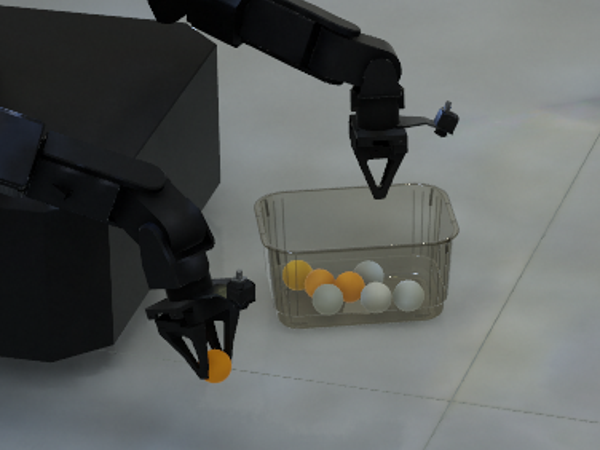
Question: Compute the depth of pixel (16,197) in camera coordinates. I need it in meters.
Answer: 3.73 meters

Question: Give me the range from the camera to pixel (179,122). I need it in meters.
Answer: 4.14 meters

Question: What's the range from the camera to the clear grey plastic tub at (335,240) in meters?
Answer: 4.17 meters

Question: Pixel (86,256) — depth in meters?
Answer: 3.89 meters

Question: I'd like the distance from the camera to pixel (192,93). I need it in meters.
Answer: 4.19 meters

